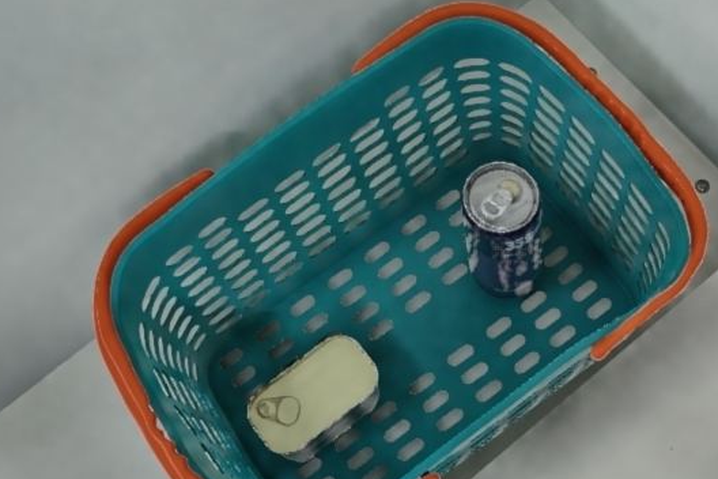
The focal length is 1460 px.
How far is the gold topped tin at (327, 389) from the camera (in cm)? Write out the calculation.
True size: about 10.0 cm
Opposite edges: (263, 441), (368, 357)
Size in the image = sqrt((368 - 263)^2 + (441 - 357)^2) = 134 px
Distance from the camera = focal length * true size / size in the image = 1460 * 10.0 / 134 = 109.0 cm
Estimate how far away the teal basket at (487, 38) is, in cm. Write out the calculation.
True size: about 40.1 cm
Opposite edges: (149, 446), (628, 107)
Size in the image = sqrt((628 - 149)^2 + (446 - 107)^2) = 587 px
Distance from the camera = focal length * true size / size in the image = 1460 * 40.1 / 587 = 99.7 cm
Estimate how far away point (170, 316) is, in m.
1.08
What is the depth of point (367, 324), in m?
1.17
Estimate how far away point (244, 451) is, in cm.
112.7
